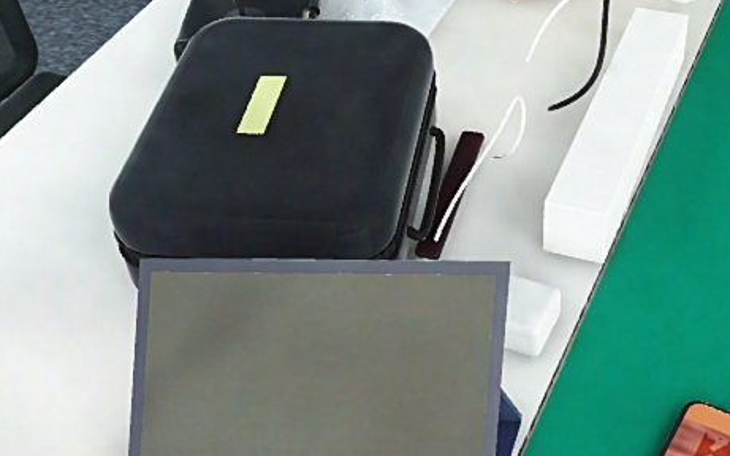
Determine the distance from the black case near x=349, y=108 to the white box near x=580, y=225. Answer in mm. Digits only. 188
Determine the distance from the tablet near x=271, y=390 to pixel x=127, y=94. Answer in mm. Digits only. 447
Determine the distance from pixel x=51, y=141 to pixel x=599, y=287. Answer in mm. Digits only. 494
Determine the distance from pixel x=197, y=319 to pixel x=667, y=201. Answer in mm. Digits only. 381
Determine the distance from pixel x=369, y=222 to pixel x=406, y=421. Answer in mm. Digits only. 144
